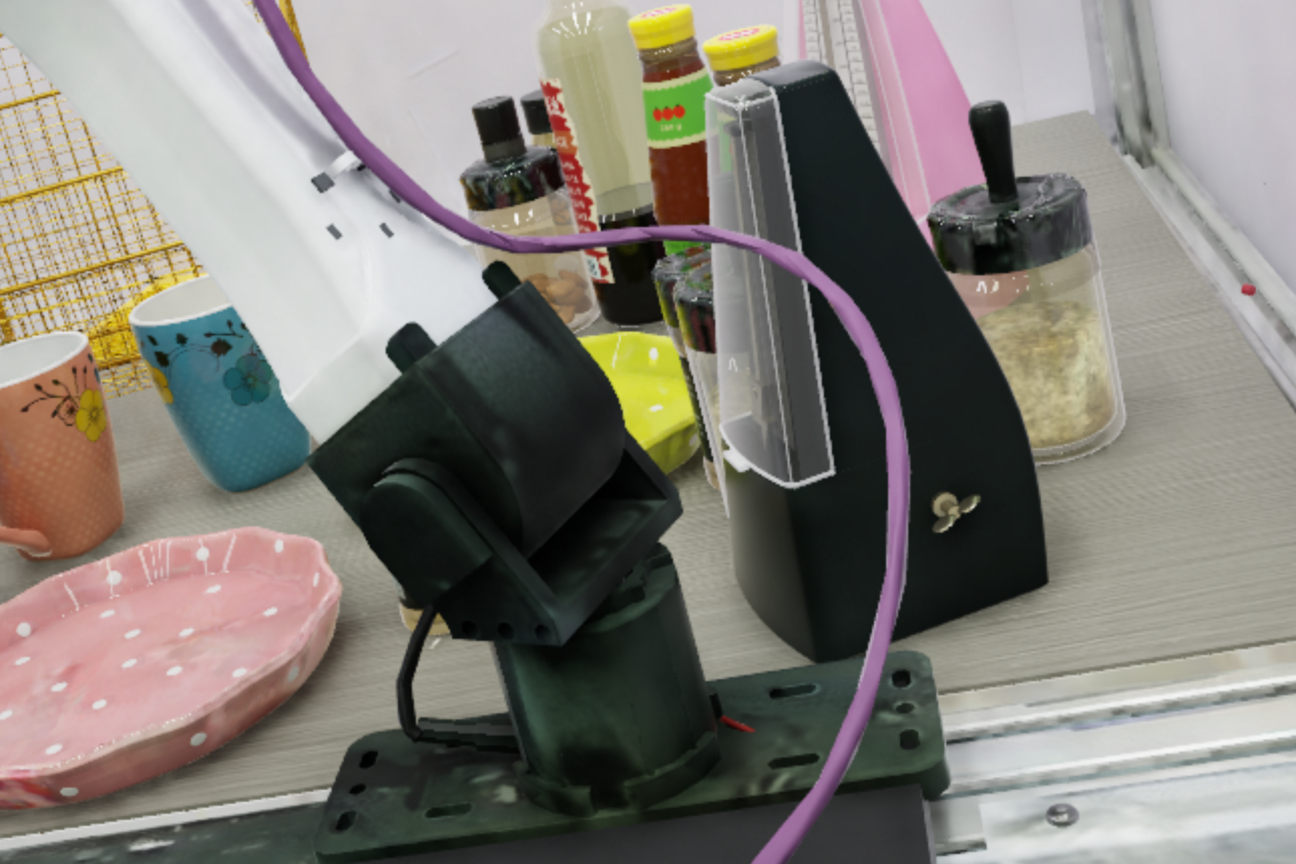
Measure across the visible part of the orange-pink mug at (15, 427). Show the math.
Real size: about 11.9 cm
Edges: (3, 345), (36, 562)
Size in the image = sqrt((36 - 3)^2 + (562 - 345)^2) = 219 px
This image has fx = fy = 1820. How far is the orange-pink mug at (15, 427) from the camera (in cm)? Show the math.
Depth = focal length * real size / size in the image = 1820 * 11.9 / 219 = 98.9 cm
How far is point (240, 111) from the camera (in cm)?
54.4
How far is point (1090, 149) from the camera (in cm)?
115.5
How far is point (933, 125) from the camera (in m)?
0.899
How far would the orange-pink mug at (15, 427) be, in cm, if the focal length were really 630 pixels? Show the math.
Depth = focal length * real size / size in the image = 630 * 11.9 / 219 = 34.2 cm
